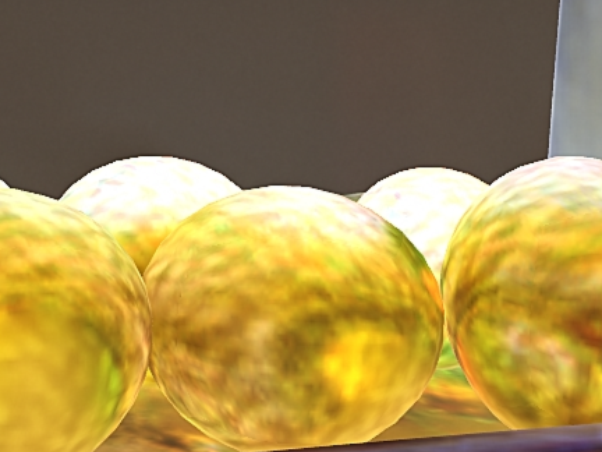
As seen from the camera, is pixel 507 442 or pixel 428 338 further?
pixel 428 338

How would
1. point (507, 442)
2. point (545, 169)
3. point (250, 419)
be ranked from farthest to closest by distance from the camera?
point (545, 169) > point (250, 419) > point (507, 442)

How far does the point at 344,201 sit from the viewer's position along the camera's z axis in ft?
0.626

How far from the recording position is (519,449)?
0.098 meters

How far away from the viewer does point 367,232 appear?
0.183 metres

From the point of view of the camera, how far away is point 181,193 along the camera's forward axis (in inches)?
8.68

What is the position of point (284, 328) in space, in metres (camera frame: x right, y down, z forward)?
(-0.003, 0.017, 0.170)

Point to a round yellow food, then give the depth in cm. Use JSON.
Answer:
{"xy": [234, 290], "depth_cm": 17.2}

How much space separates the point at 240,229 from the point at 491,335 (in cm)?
5.1

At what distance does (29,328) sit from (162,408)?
0.079 metres

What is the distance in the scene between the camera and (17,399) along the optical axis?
5.95 inches

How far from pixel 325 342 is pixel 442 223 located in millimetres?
79

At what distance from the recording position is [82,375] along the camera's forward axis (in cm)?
15.7

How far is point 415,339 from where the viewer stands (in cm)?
18.1

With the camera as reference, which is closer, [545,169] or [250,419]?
[250,419]

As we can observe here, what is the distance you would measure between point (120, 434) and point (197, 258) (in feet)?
0.169

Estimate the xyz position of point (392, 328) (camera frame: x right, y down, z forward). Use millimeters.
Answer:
(15, 18, 177)

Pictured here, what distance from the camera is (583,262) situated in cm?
17.9
